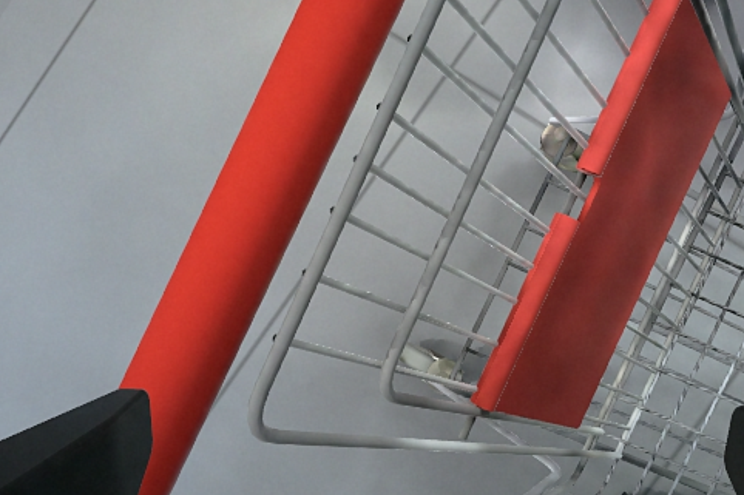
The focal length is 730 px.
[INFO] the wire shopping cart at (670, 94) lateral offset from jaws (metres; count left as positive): -0.168
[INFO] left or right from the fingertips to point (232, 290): left
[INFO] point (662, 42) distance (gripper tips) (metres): 0.378
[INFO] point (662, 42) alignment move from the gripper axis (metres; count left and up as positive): [-0.151, 0.053]
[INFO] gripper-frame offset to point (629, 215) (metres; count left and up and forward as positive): [-0.149, -0.052, 0.358]
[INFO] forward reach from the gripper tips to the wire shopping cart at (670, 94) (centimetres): 36.5
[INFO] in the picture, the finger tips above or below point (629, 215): below
